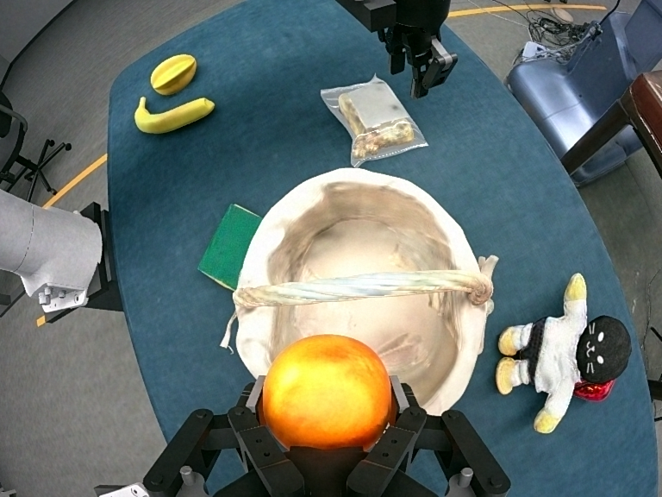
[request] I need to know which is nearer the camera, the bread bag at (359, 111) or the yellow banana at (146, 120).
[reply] the bread bag
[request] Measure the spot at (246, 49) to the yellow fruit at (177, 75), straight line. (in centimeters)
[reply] 14.3 cm
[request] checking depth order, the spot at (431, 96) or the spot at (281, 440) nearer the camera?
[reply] the spot at (281, 440)
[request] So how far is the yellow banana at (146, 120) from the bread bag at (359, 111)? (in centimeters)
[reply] 37.3 cm
